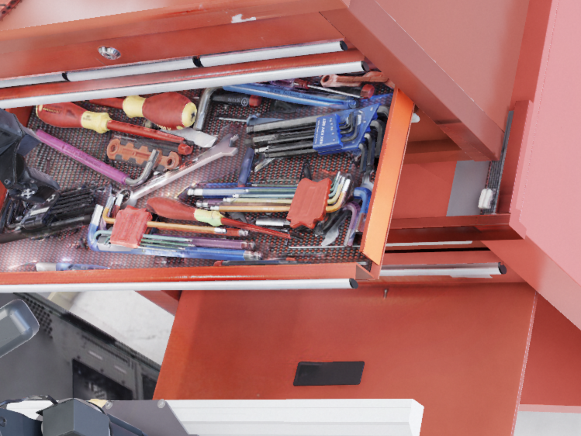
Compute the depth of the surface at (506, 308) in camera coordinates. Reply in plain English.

Relative to the camera, the surface at (506, 308) sits at a depth of 1.75 metres.

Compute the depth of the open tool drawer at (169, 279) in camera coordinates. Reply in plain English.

Relative to the camera, the open tool drawer at (169, 279) sits at a depth of 1.58 metres.

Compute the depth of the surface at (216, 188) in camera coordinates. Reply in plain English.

Relative to the camera, the surface at (216, 188) sits at a depth of 1.62 metres.

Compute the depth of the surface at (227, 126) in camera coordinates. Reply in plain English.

Relative to the camera, the surface at (227, 126) sits at a depth of 1.66 metres.

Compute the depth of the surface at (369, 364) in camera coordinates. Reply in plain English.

Relative to the camera, the surface at (369, 364) sits at a depth of 1.82 metres.

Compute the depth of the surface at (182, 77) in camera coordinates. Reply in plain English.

Relative to the camera, the surface at (182, 77) sits at a depth of 1.60 metres.

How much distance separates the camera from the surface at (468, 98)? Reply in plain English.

The surface at (468, 98) has a depth from the camera of 1.56 metres.

